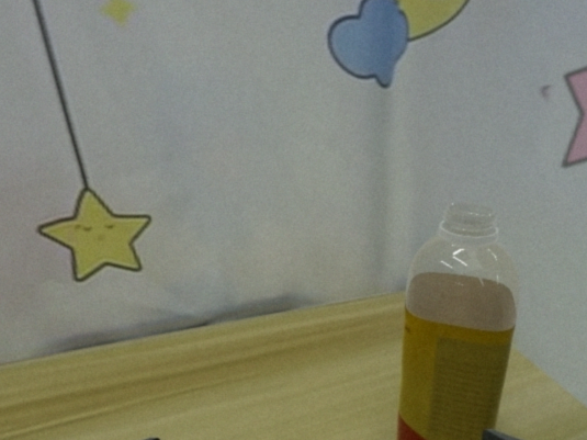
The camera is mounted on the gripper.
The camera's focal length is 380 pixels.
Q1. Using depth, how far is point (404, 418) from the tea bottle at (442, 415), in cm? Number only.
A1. 2.4

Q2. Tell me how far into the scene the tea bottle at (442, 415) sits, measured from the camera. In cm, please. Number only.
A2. 19.5

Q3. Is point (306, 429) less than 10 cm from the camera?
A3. No.

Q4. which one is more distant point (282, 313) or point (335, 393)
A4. point (282, 313)

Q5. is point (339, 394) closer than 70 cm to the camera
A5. Yes.

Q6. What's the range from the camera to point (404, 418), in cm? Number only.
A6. 20.8

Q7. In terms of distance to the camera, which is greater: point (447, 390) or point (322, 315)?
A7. point (322, 315)

